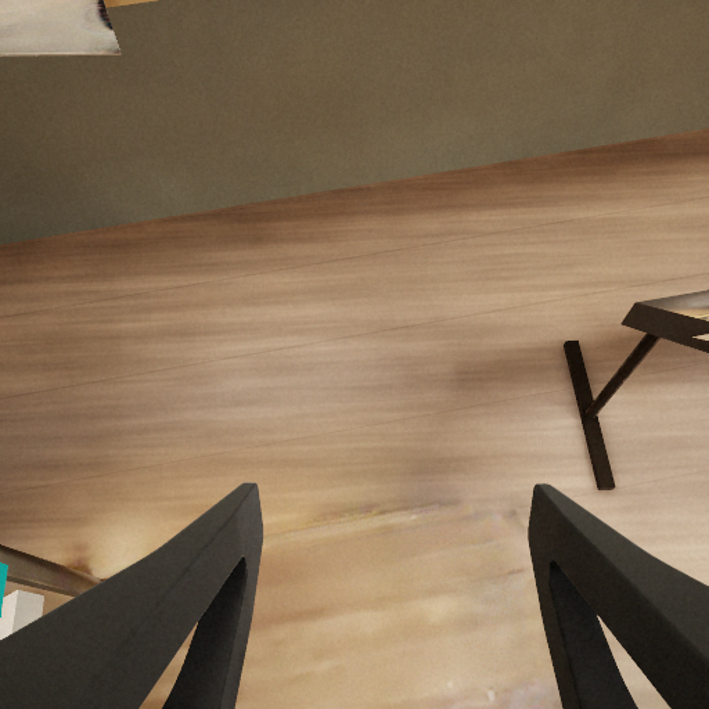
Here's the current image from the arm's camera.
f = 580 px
Identify whichever of the spot at pixel (225,551) and the spot at pixel (684,619) lies farther from the camera.
spot at pixel (225,551)

Not the pixel distance, the real one: how far is the spot at pixel (201,702) from the spot at pixel (684,619)? Measure in cm. Leave out the unit.
7.3

For my depth test, please say which of the spot at pixel (229,687) and the spot at pixel (695,583) is the farther object.
spot at pixel (229,687)

Find the depth of the spot at pixel (201,702). Measure in cm. Leave out the unit.
9.3

Straight-line distance, the spot at pixel (587,676) to the spot at pixel (695,583)? Measure in cm. Leave out the unit.
3.2

